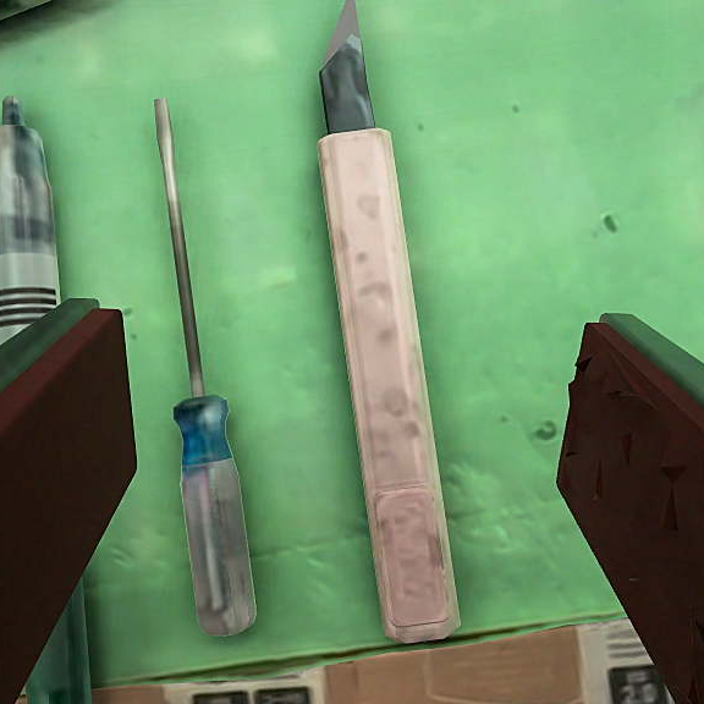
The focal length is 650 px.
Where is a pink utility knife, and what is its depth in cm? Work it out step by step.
Location: (402, 454)
Opposite edges: (336, 25), (424, 641)
Apparent size = √((424 − 336)² + (641 − 25)²) = 622 px
Real size ≈ 13.7 cm
Distance from the camera = focal length × real size / apparent size = 650 × 13.7 / 622 = 14.3 cm
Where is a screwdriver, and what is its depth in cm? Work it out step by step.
Location: (210, 488)
Opposite edges: (160, 97), (229, 635)
Apparent size = √((229 − 160)² + (635 − 97)²) = 542 px
Real size ≈ 11.9 cm
Distance from the camera = focal length × real size / apparent size = 650 × 11.9 / 542 = 14.3 cm
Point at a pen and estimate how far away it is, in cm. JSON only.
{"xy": [22, 248], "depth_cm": 14.2}
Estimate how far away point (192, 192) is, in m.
0.154
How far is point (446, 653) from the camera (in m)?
0.149
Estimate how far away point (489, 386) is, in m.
0.152
